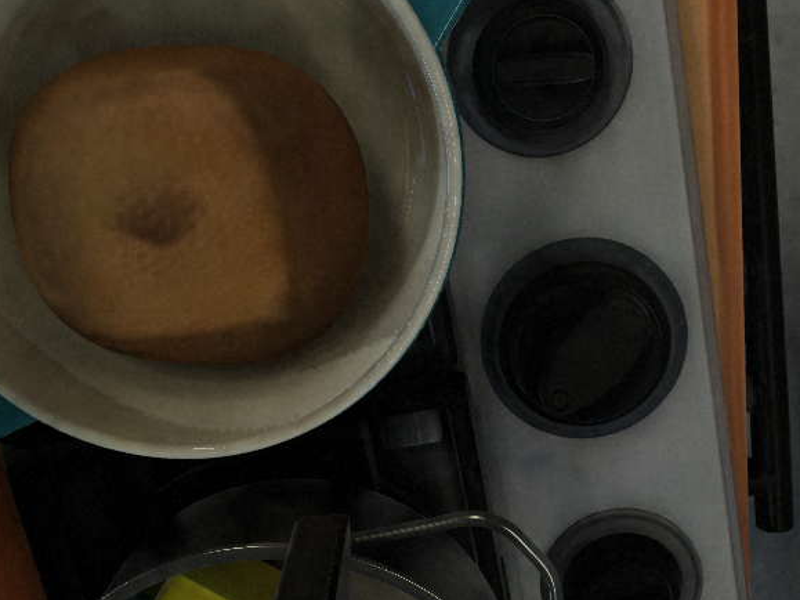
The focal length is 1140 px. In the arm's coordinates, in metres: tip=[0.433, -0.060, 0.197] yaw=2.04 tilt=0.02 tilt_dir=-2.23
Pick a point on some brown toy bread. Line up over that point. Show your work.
Brown toy bread: pixel (224, 169)
Going straight down, the gripper lands at: (548, 299)
Offset right in the image ~ -0.076 m
Offset up in the image ~ 0.042 m
Image right, in the arm's axes = (cos(yaw), sin(yaw)) = (cos(2.04), sin(2.04)) = (-0.452, 0.892)
Image up, in the arm's axes = (-sin(yaw), cos(yaw)) = (-0.892, -0.452)
Move = offset right * image right + offset up * image up = -0.076 * (-0.452, 0.892) + 0.042 * (-0.892, -0.452) = (-0.003, -0.087) m
Goal = tip + move = (0.433, -0.060) + (-0.003, -0.087) = (0.430, -0.147) m
Length of the move = sqrt((-0.003)**2 + (-0.087)**2) = 0.087 m
Lined up before the move (within 0.02 m)? 0.087 >= 0.02, so no
